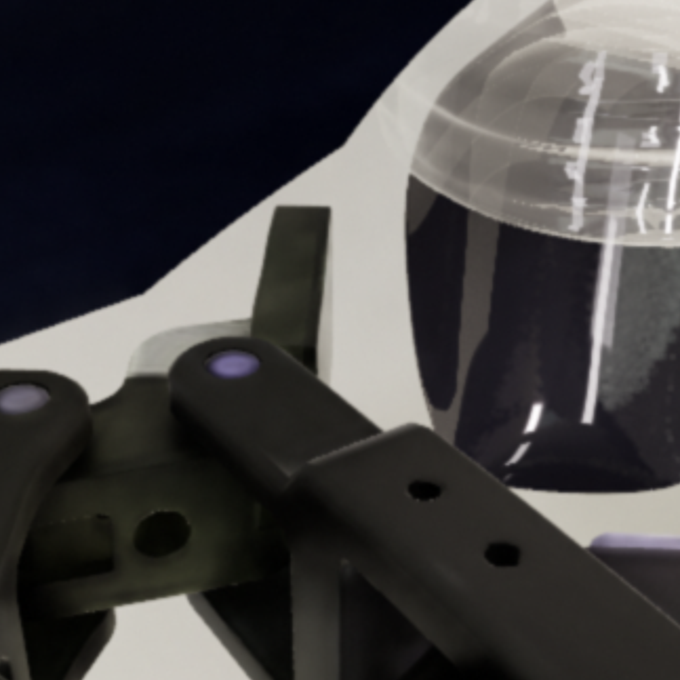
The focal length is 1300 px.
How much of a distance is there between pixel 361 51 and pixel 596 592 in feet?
0.237

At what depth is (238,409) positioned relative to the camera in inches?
4.42

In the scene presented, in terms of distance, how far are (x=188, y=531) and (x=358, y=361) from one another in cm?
73.9

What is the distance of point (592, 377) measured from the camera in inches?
8.16

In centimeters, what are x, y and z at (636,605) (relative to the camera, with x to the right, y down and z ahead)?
(1.9, 1.7, 8.4)

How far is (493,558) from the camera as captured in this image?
3.56 inches

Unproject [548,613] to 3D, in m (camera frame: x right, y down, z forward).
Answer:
(0.013, 0.018, 0.083)

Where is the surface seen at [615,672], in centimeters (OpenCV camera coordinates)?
(1.7, 2.0, 7.9)

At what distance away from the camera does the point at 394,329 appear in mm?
862

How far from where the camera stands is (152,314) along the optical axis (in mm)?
758

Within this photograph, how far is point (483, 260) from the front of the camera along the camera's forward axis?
0.195 metres

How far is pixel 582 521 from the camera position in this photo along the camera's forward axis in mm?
1076

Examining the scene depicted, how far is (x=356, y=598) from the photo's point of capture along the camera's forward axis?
0.330 ft

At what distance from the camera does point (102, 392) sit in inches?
30.21
